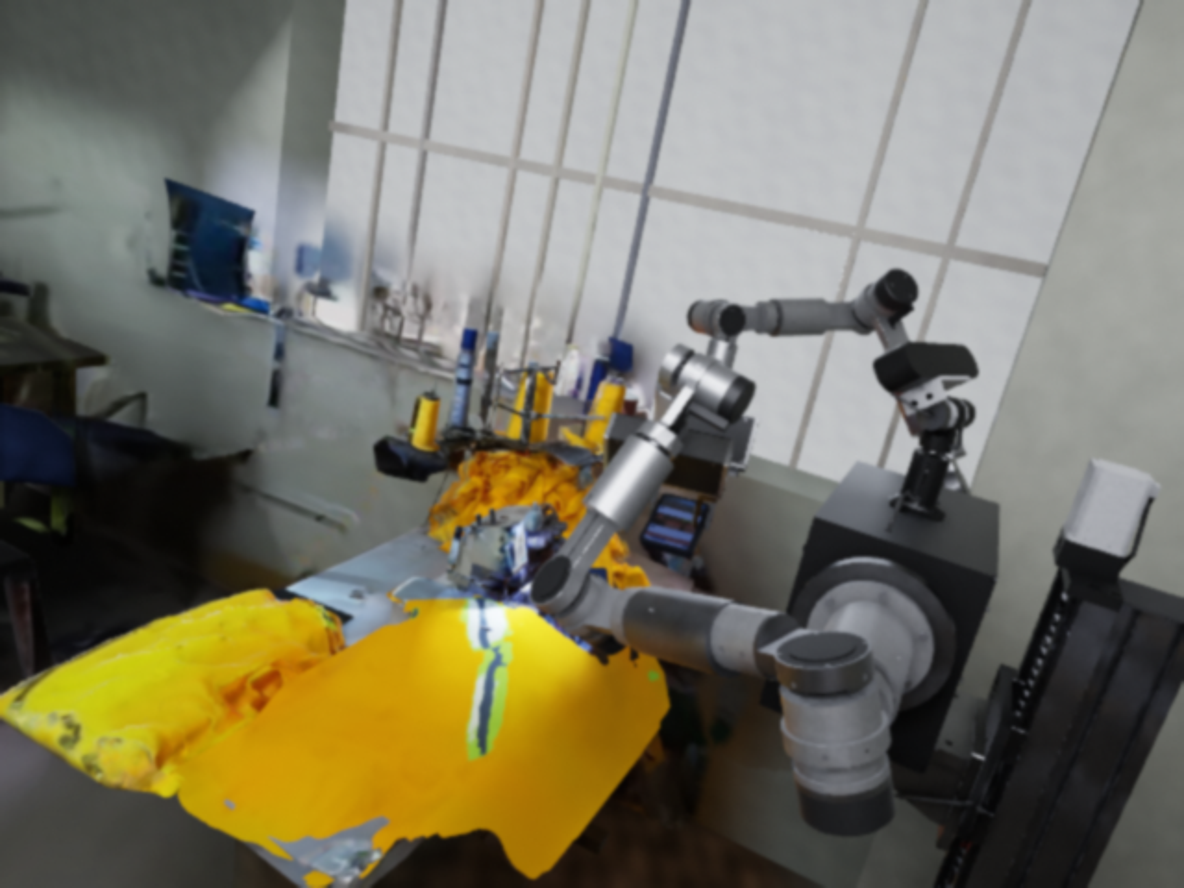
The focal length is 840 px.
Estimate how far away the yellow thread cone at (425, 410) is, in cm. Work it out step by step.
Actual span ≈ 10.1 cm
Edge pixels: (420, 443), (428, 392)
Apparent span = √((428 - 420)² + (443 - 392)²) = 52 px
Distance from the camera = focal length · actual span / apparent span = 840 · 10.1 / 52 = 163.2 cm
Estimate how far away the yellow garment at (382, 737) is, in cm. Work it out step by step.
Actual span ≈ 68.0 cm
Edge pixels: (228, 737), (653, 737)
Apparent span = 653 - 228 = 425 px
Distance from the camera = focal length · actual span / apparent span = 840 · 68.0 / 425 = 134.4 cm
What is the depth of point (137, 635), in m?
1.27
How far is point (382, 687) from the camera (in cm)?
125.3
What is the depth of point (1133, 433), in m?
1.62
